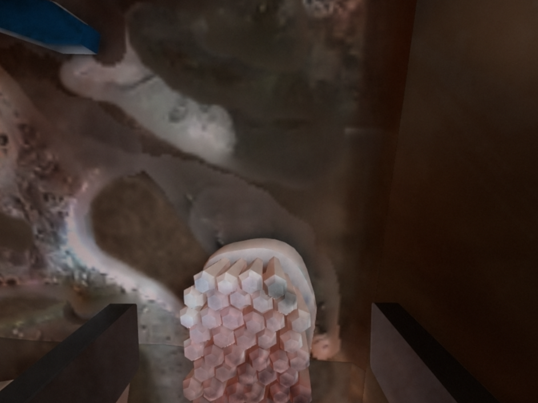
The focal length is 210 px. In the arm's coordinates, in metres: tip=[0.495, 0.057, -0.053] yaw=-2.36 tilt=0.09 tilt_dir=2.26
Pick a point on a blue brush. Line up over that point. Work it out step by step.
Blue brush: at (61, 32)
Spot straight below the gripper: (259, 296)
Gap right in the picture ≈ -0.073 m
Gap up in the picture ≈ 0.104 m
Picture right, in the arm's axes = (cos(yaw), sin(yaw)) = (cos(-2.36), sin(-2.36)) = (-0.710, -0.704)
Picture up, in the arm's axes = (-sin(yaw), cos(yaw)) = (0.704, -0.710)
Move = gap right * picture right + gap up * picture up = -0.073 * (-0.710, -0.704) + 0.104 * (0.704, -0.710) = (0.125, -0.022) m
New position = tip + move = (0.495, 0.057) + (0.125, -0.022) = (0.620, 0.035) m
Length of the move = sqrt(0.125^2 + (-0.022)^2) = 0.127 m
Lined up to begin with (within 0.02 m)? 0.127 >= 0.02, so no
